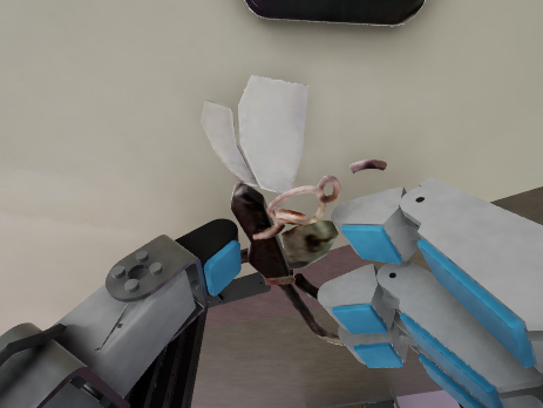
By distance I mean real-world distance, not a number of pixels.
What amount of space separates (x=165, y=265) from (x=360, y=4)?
0.128 m

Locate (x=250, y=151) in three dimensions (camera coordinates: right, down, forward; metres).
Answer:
(-0.008, -0.020, 0.091)

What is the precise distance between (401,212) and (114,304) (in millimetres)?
103

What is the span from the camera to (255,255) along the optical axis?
115 mm

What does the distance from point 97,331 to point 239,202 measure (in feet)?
0.191

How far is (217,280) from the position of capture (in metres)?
0.101

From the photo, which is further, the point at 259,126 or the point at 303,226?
the point at 303,226

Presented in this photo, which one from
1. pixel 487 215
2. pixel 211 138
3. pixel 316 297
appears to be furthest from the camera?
pixel 316 297

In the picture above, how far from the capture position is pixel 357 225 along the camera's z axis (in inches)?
3.86

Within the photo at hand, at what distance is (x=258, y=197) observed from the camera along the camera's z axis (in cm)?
10.2

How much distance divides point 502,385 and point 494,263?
3.6 centimetres

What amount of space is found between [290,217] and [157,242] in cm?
5.1

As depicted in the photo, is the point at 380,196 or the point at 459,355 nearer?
the point at 459,355

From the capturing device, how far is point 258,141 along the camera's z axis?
3.50 inches

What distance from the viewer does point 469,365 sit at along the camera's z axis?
71 mm

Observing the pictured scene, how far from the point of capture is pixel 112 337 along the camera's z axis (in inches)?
2.73

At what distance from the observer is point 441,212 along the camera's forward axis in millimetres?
76

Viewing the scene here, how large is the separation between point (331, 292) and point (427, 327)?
43 millimetres

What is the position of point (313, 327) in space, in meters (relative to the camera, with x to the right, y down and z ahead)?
(0.030, 0.087, 0.169)

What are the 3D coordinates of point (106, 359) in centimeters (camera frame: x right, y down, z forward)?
(-4.5, 4.2, 6.7)

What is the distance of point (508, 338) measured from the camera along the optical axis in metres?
0.055

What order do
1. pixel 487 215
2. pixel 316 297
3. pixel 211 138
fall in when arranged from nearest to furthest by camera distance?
pixel 487 215 → pixel 211 138 → pixel 316 297
